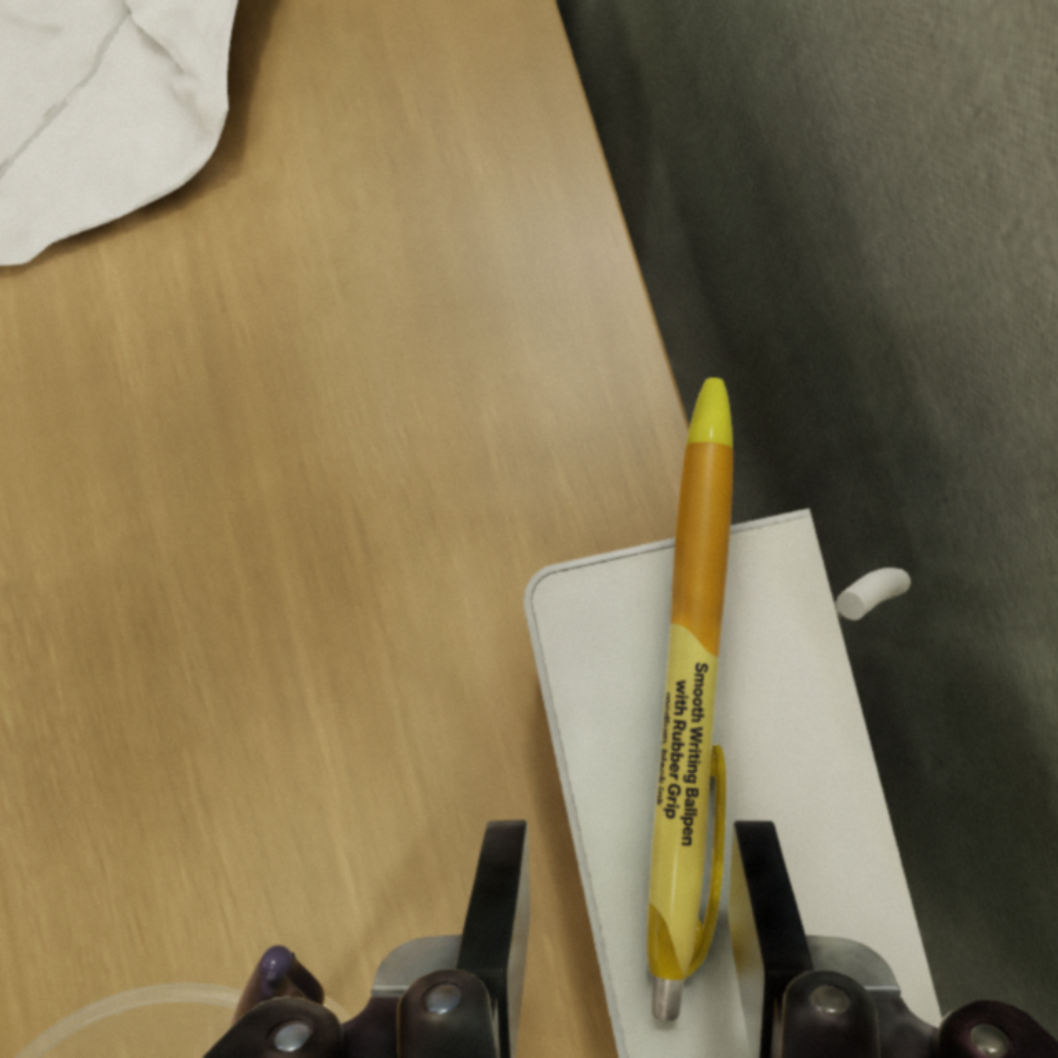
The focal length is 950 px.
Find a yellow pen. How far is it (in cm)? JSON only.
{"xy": [682, 765], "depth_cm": 20.1}
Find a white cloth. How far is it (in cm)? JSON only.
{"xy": [51, 73], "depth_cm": 32.4}
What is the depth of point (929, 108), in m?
0.285
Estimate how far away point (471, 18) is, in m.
0.331
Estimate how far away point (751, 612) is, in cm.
21.8
